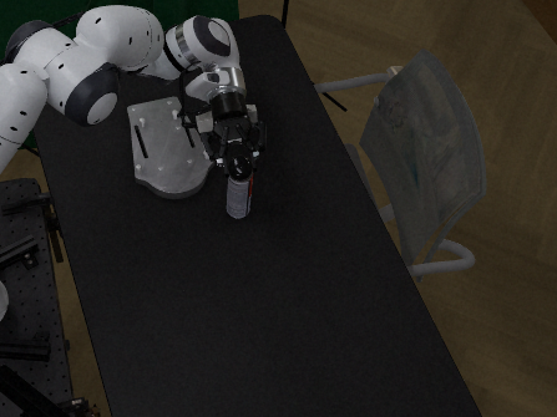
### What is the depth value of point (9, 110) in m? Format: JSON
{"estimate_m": 1.41}

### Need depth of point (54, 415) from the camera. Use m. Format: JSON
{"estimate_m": 1.42}

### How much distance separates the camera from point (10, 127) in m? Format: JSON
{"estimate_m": 1.42}

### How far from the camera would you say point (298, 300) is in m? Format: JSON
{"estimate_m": 1.88}

